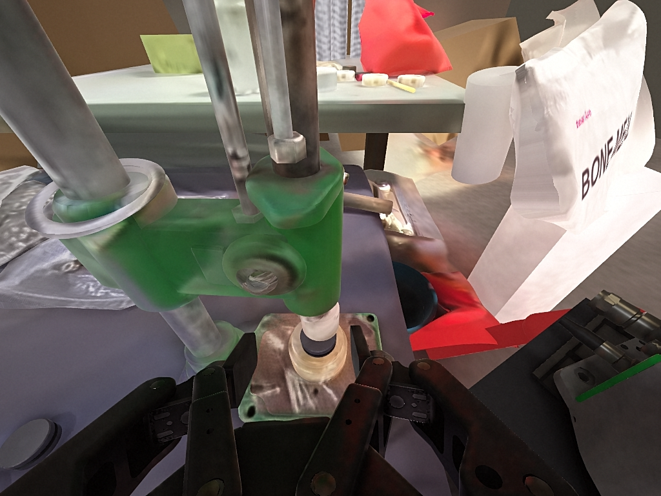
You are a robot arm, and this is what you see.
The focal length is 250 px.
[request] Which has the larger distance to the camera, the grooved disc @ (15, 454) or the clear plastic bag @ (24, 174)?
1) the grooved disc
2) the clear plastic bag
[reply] 2
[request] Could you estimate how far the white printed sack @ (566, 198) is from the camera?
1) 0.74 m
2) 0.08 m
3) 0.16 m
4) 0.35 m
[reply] 4
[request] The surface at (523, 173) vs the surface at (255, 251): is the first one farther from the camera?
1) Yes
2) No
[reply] 1
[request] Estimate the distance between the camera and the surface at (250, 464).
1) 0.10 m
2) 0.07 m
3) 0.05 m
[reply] 2
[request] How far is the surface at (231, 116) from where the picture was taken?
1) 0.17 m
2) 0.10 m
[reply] 2
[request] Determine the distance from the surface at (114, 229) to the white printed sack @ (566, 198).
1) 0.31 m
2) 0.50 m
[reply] 2
